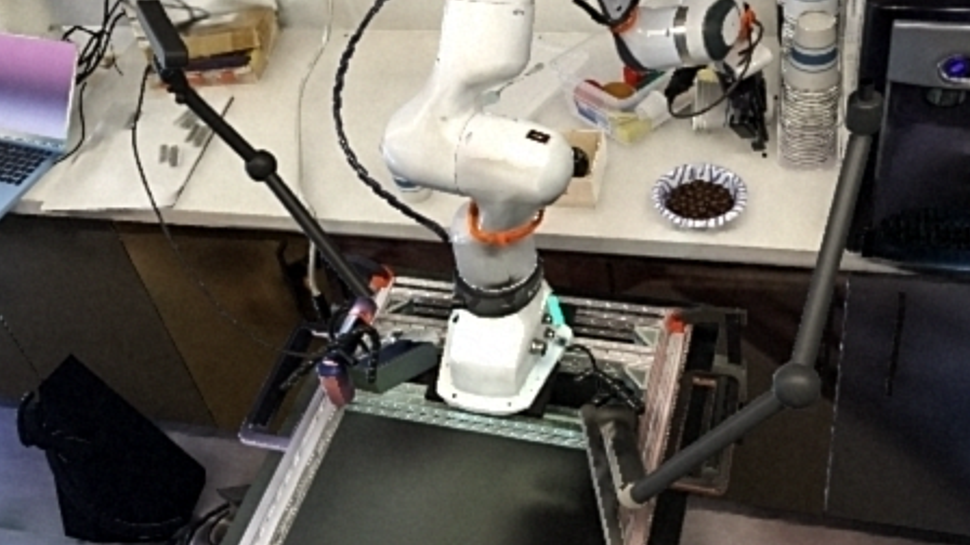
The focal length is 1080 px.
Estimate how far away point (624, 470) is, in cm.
125.4
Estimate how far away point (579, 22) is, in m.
2.190
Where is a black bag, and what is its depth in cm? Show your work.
Location: (120, 459)
Edge pixels: (19, 402), (173, 534)
Apparent size = √((173 - 19)² + (534 - 402)²) = 203 px
Actual size ≈ 45.2 cm
Distance from the camera = focal length · actual size / apparent size = 1080 · 45.2 / 203 = 240.5 cm
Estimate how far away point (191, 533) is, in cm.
245.8
